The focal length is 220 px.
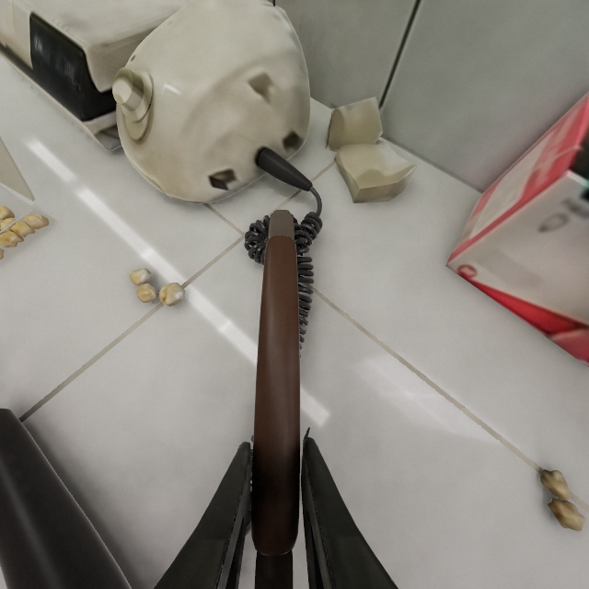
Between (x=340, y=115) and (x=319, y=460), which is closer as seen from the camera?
(x=319, y=460)

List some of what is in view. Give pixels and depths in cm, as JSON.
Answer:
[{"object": "cream micromotor control box", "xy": [248, 82], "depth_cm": 14.6}]

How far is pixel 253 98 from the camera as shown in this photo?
153 mm

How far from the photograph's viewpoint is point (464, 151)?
20.7 cm

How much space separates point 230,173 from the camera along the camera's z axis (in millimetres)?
175

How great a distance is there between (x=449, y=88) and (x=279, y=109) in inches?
5.66

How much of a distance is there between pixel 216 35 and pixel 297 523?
25.1cm

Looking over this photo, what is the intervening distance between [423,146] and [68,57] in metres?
0.307

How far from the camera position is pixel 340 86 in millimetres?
237

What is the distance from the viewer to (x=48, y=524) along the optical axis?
0.095 meters

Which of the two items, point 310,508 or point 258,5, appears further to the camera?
point 258,5

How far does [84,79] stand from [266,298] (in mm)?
225

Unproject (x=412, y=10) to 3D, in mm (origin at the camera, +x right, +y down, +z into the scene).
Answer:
(89, -215, 169)

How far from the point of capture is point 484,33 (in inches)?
6.11

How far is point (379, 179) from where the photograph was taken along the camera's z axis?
19.1 centimetres

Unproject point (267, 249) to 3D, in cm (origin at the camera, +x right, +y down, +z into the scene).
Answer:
(-1.4, -2.4, 11.9)

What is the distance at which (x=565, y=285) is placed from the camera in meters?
0.134

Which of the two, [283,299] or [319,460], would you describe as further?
[283,299]
